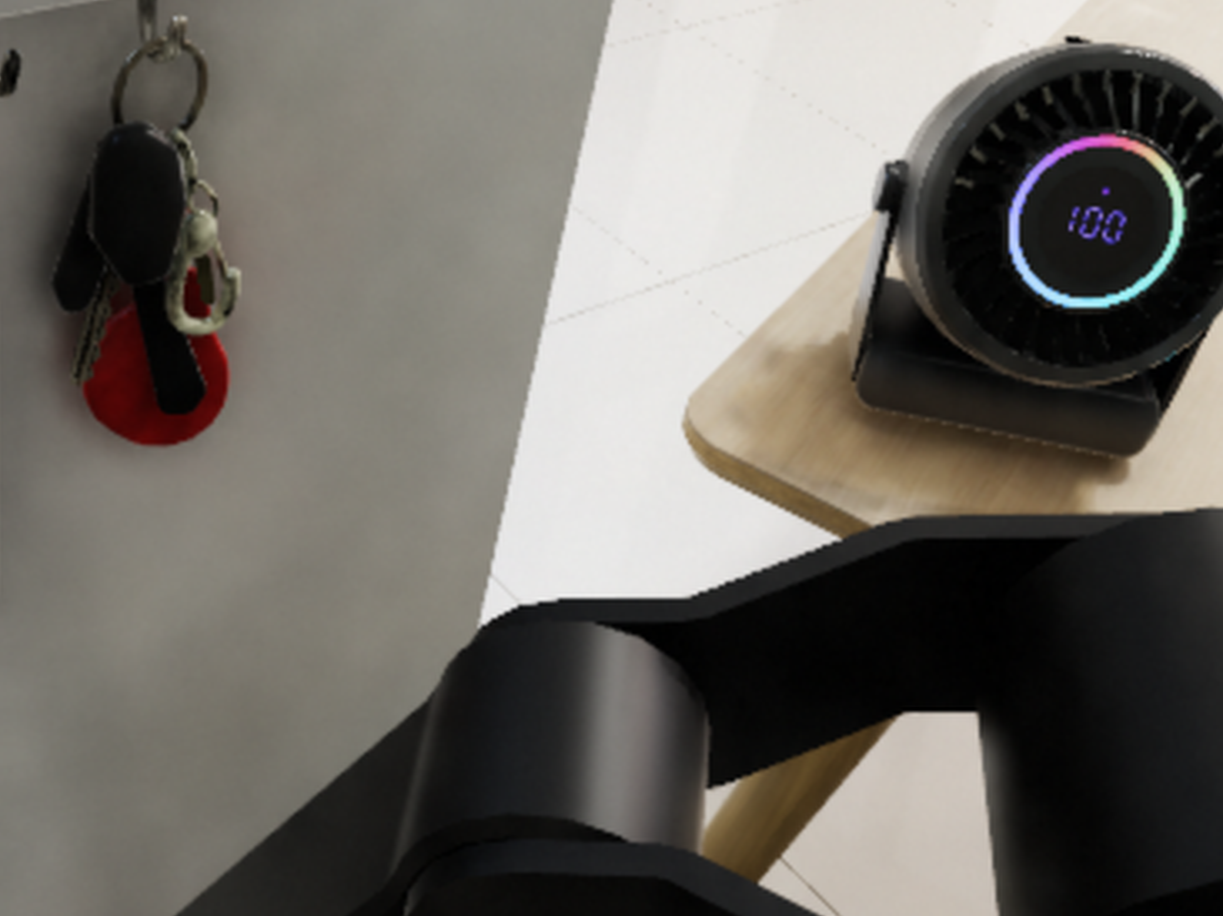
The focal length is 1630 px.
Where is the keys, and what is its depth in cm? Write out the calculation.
Position in the image: (182, 369)
Opposite edges: (56, 258), (216, 233)
Apparent size = √((216 - 56)² + (258 - 233)²) = 162 px
True size ≈ 4.3 cm
Depth = focal length · true size / apparent size = 1630 · 4.3 / 162 = 43.3 cm
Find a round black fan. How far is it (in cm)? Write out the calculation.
Position in the image: (1097, 172)
Opposite edges: (1021, 437), (1100, 44)
Apparent size = √((1100 - 1021)² + (437 - 44)²) = 401 px
True size ≈ 18.6 cm
Depth = focal length · true size / apparent size = 1630 · 18.6 / 401 = 75.6 cm
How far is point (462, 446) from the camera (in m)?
0.610
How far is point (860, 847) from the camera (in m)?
1.591
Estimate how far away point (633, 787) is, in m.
0.205
